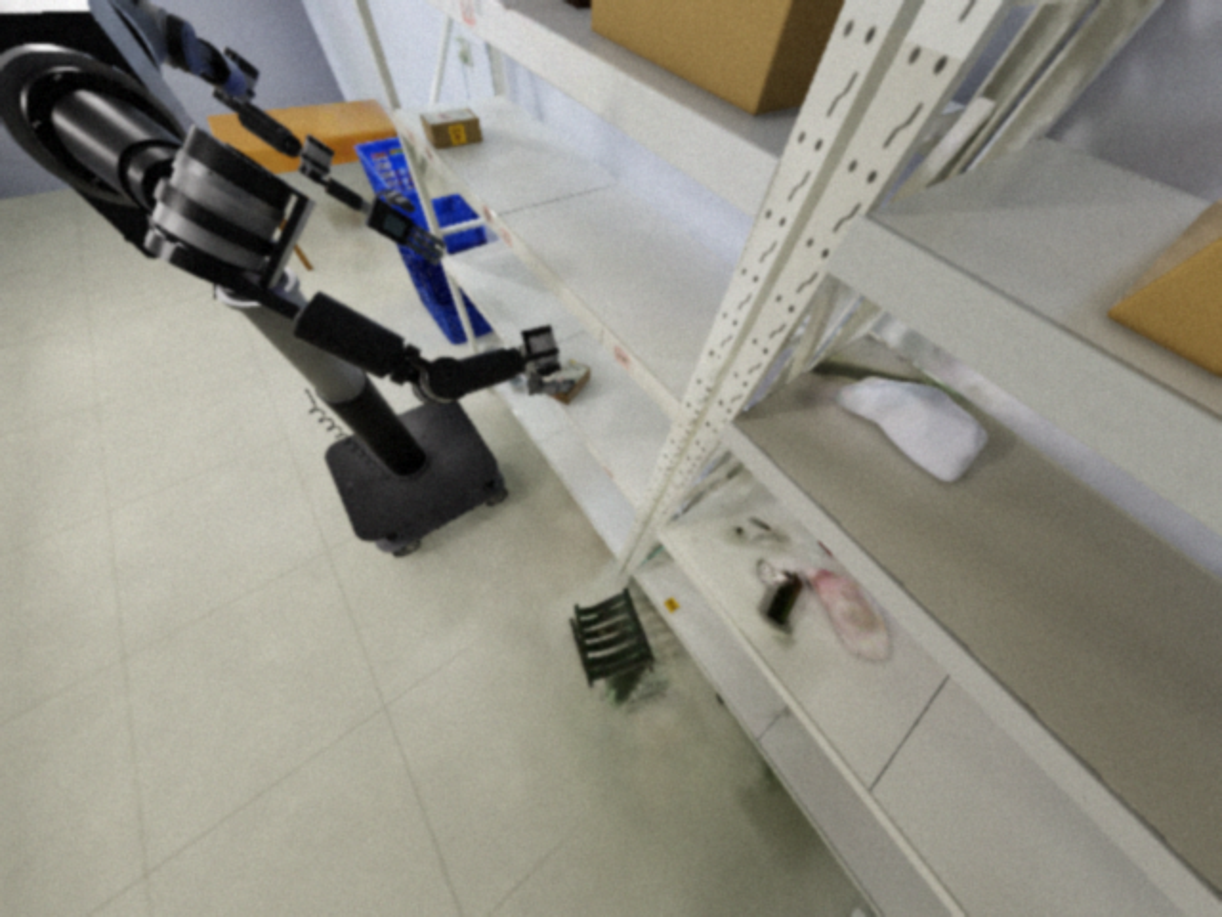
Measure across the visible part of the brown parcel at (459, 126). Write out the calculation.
True size ≈ 15.6 cm
Edges: (424, 132), (479, 124)
Apparent size = √((479 − 424)² + (132 − 124)²) = 56 px
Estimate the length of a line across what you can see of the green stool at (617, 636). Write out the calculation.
True size ≈ 27.3 cm
Edges: (578, 648), (643, 629)
Apparent size = √((643 − 578)² + (648 − 629)²) = 68 px
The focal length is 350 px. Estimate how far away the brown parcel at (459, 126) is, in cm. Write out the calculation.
Distance from the camera = focal length × true size / apparent size = 350 × 15.6 / 56 = 97.5 cm
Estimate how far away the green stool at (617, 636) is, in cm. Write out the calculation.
Distance from the camera = focal length × true size / apparent size = 350 × 27.3 / 68 = 140.5 cm
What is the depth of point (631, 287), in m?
0.791
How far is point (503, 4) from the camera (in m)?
0.511
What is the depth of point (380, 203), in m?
1.217
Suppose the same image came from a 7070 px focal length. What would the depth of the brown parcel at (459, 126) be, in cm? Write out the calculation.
Distance from the camera = focal length × true size / apparent size = 7070 × 15.6 / 56 = 1969.5 cm
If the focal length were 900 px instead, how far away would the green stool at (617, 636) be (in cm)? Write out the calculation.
Distance from the camera = focal length × true size / apparent size = 900 × 27.3 / 68 = 361.3 cm
